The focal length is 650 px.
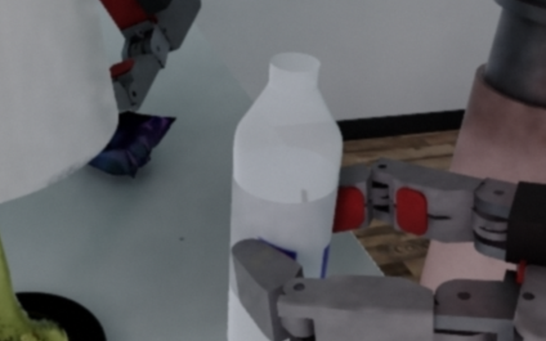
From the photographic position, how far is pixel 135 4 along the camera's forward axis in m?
0.643

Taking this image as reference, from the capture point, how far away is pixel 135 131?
668 millimetres

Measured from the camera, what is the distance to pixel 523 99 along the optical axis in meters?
0.723

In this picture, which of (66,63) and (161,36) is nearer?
(66,63)

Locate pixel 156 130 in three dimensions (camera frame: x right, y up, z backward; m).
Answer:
(-0.121, 0.041, -0.668)

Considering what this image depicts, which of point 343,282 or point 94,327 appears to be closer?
point 343,282

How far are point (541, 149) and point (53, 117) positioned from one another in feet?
1.923

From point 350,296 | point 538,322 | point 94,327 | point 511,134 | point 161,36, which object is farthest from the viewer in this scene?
point 511,134

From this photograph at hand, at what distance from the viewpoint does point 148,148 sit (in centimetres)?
67.3

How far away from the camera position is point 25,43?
28.6 cm

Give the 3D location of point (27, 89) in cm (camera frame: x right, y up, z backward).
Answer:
(-11.2, 3.7, -29.4)

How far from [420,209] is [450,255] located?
48.9 cm

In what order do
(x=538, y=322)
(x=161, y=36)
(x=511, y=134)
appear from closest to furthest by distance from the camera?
(x=538, y=322), (x=161, y=36), (x=511, y=134)

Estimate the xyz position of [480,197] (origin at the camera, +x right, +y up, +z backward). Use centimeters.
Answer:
(12.0, -1.6, -37.3)

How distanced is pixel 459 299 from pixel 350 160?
202.8 centimetres

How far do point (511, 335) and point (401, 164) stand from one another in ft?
0.526

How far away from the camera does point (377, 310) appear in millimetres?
295

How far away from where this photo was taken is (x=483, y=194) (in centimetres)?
37.6

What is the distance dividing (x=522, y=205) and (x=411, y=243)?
5.370 ft

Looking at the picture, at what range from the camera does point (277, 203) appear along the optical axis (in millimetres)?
345

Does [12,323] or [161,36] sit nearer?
[12,323]

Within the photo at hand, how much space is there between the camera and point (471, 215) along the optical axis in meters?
0.389

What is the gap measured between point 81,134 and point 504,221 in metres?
0.238
